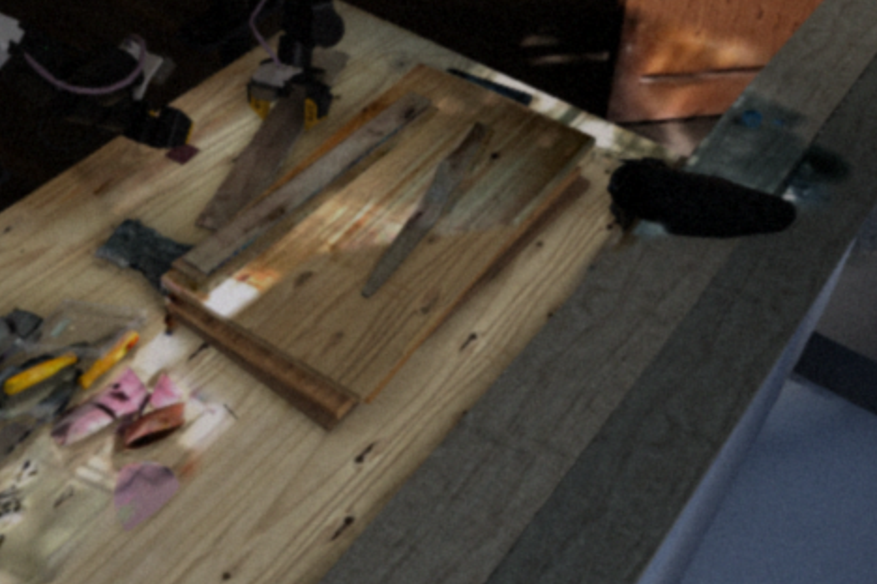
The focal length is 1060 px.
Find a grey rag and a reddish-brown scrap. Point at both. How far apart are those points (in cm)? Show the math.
Grey rag: at (4, 343), depth ~ 135.6 cm
Reddish-brown scrap: at (154, 422), depth ~ 127.5 cm
Offset in the image plane ~ 23.1 cm
Depth offset = 135.6 - 127.5 = 8.1 cm
Distance = sqrt(offset in the image plane**2 + depth offset**2) = sqrt(23.1**2 + 8.1**2) = 24.5 cm
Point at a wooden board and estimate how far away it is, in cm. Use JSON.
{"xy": [521, 160], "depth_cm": 158.8}
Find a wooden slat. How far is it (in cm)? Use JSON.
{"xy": [265, 214], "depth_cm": 146.0}
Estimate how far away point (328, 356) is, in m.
1.30
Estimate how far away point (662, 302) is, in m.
1.43
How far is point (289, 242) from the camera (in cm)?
144.2
